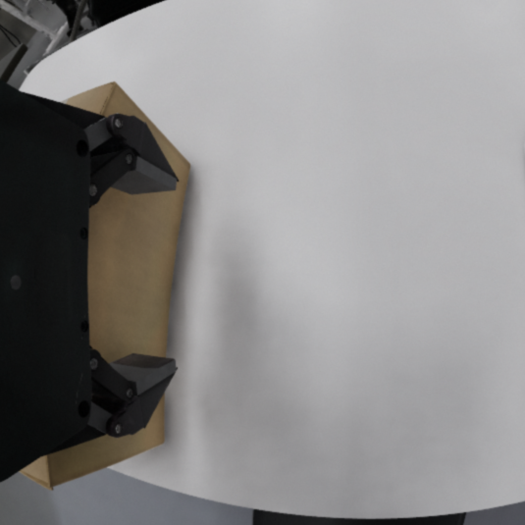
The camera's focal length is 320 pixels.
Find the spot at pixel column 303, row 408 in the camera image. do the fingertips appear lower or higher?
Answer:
In the camera image, the fingertips appear higher than the spot at pixel column 303, row 408.
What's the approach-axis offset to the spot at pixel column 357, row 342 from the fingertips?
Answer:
Roughly 0.038 m.
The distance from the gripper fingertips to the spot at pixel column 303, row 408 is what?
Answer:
Roughly 0.114 m.
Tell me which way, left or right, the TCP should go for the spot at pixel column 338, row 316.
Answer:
right
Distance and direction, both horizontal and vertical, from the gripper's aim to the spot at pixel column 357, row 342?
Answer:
Needs 0.105 m right and 0.041 m down to point at the spot at pixel column 357, row 342.
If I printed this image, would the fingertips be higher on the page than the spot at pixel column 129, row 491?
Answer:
Yes.
